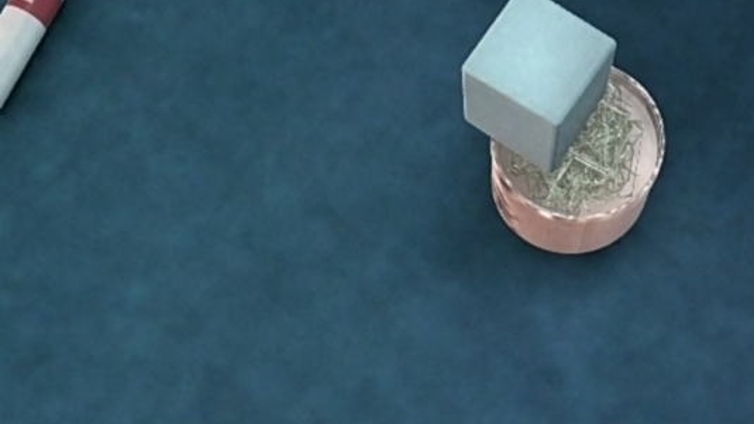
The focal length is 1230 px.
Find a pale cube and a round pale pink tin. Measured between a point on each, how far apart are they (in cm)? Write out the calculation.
Pale cube: at (537, 41), depth: about 39.6 cm
Round pale pink tin: at (615, 173), depth: about 42.3 cm
Gap in the image plane: about 4.7 cm
Depth gap = 42.3 - 39.6 = 2.7 cm
Distance = sqrt(gap in the image plane^2 + depth gap^2) = sqrt(4.7^2 + 2.7^2) = 5.4 cm
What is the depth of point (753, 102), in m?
0.469
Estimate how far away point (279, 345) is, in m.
0.450
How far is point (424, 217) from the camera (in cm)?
46.0
